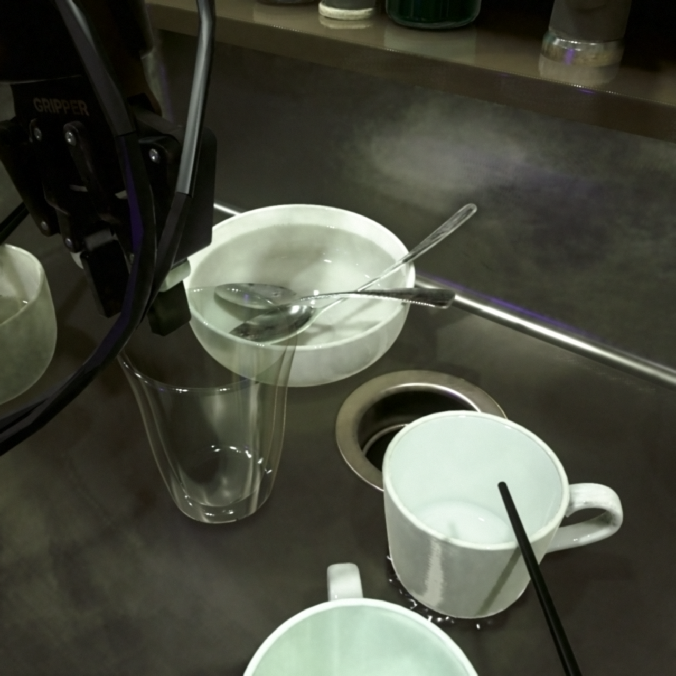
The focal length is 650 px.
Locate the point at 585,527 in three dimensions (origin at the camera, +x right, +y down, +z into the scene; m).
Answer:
(0.125, 0.095, 0.327)

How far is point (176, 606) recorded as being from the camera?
0.33m

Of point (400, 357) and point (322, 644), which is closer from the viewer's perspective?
point (322, 644)

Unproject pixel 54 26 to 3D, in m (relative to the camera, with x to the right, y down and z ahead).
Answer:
(-0.104, -0.114, 0.238)

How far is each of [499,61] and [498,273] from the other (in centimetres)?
14.9

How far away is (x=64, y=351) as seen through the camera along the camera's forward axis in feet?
1.58

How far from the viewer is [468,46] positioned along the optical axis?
0.43m

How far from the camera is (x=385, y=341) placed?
42.5 centimetres

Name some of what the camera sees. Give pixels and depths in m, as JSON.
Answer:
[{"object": "utensil", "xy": [567, 655], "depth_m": 0.236}, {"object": "white mug", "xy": [458, 465], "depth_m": 0.322}, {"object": "clear glass", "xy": [197, 395], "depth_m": 0.290}, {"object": "silver spoon", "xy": [452, 223], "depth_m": 0.448}]

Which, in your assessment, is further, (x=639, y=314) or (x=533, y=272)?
(x=533, y=272)

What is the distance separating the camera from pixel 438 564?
0.29m

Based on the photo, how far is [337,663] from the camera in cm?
27.5

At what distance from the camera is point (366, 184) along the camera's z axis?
519 mm

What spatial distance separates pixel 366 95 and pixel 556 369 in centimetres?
24.4

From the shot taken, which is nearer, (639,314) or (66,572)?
(66,572)

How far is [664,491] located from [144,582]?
303mm

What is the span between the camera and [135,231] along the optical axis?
6.57 inches

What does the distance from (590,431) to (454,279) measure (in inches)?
6.19
